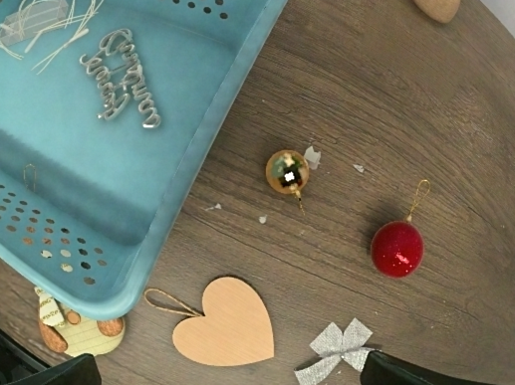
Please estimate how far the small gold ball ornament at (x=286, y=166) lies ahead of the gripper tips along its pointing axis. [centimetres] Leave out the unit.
11.1
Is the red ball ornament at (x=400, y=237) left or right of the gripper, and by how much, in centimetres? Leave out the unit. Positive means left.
-12.0
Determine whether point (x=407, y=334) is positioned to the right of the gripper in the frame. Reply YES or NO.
YES
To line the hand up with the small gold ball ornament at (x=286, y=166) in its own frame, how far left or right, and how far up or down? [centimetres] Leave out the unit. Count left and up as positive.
-3.7, 5.9
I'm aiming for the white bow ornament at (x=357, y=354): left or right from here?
right
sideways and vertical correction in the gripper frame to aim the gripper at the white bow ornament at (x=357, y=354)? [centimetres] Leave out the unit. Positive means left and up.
-10.8, -9.6
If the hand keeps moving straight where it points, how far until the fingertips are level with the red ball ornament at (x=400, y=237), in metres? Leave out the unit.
0.095
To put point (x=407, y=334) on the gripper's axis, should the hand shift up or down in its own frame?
down
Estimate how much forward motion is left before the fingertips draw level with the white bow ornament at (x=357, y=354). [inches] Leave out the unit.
4.0
